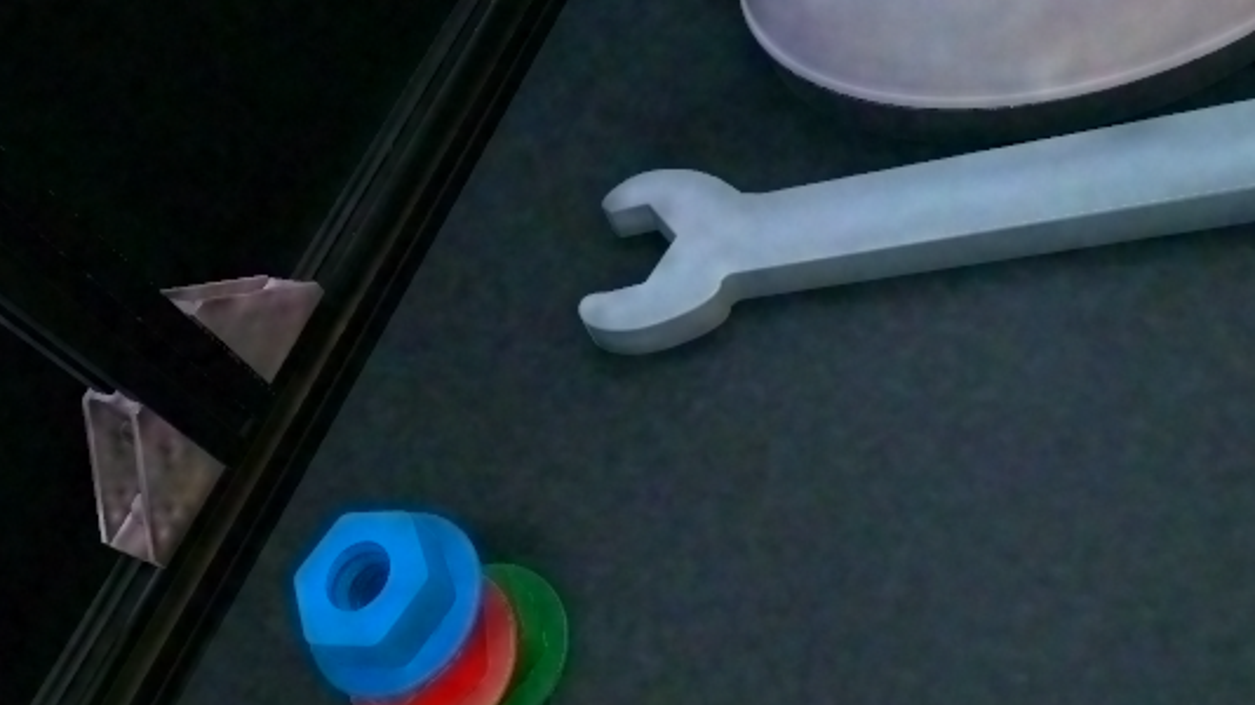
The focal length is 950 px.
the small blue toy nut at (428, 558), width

approx. 3.0 centimetres

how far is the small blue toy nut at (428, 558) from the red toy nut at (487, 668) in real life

approx. 2.4 centimetres

